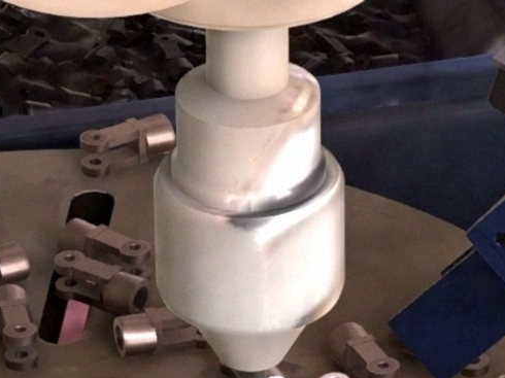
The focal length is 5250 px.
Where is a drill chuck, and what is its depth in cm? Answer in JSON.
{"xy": [213, 243], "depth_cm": 141.3}
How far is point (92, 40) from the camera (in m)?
2.416
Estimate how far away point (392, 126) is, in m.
2.140
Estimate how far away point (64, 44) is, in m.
2.411
